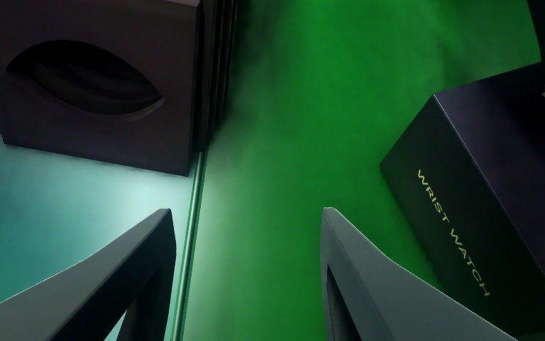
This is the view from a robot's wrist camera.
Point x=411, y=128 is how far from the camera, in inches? 8.2 in
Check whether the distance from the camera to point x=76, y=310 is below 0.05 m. no
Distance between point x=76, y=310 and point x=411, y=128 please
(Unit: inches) 6.9 in
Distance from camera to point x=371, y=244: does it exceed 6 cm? yes
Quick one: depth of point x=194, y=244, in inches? 8.6 in
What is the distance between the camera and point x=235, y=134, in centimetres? 24.6 cm
